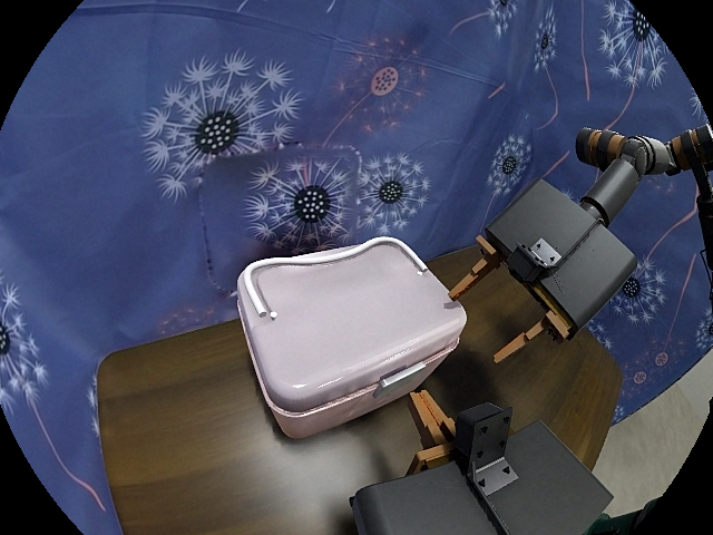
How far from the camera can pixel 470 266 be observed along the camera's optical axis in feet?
2.046

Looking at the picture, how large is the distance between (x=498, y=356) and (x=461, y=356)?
239mm

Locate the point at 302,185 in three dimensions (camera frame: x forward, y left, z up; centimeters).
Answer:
(35.1, 7.6, 11.5)

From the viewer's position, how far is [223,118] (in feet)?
0.765

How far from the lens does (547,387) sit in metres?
0.378

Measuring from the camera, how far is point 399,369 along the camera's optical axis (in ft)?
0.742

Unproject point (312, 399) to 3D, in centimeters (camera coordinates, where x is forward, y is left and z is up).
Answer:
(18.2, 3.4, -10.1)

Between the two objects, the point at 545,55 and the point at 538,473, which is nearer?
the point at 538,473

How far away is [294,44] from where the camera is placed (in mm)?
202

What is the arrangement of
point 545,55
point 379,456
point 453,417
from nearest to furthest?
point 379,456
point 453,417
point 545,55

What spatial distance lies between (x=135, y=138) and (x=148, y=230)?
113mm

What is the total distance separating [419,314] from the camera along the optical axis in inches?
9.80

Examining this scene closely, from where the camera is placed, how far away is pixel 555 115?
1.508 feet

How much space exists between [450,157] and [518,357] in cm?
40.2

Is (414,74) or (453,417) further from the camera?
(453,417)

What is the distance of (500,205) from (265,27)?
704 millimetres

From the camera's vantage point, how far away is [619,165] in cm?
16.3

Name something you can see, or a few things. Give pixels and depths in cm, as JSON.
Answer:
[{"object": "pink medical kit", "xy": [314, 333], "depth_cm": 21.3}]
